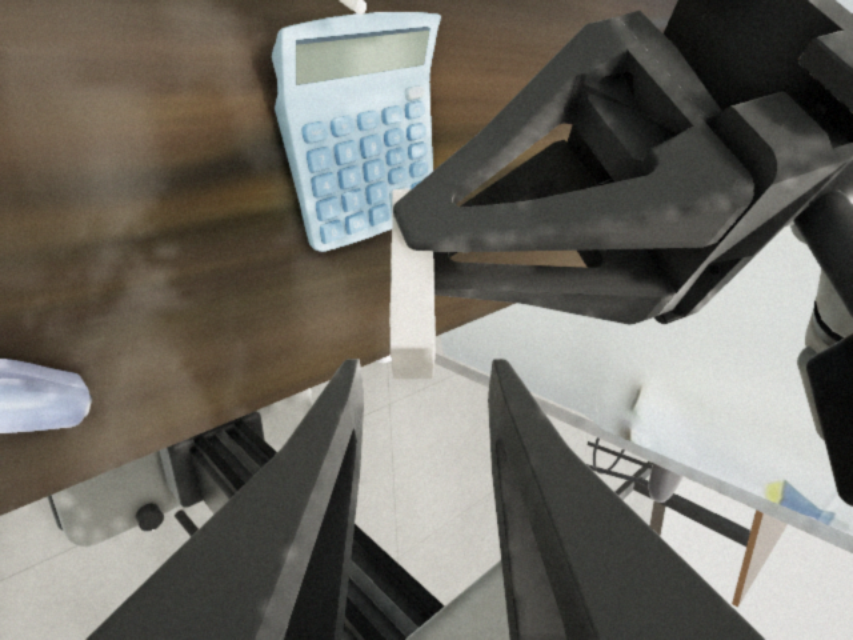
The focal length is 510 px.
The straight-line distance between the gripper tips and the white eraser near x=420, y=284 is 0.023 m.
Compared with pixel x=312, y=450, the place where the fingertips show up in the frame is higher.
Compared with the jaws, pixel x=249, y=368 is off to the left.
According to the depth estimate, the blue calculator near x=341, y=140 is 0.359 m from the camera.
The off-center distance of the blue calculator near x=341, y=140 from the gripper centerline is 0.059 m to the left.
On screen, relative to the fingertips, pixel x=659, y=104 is higher.
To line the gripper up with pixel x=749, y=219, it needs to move 0.081 m to the right.
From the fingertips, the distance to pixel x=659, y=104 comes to 0.089 m.
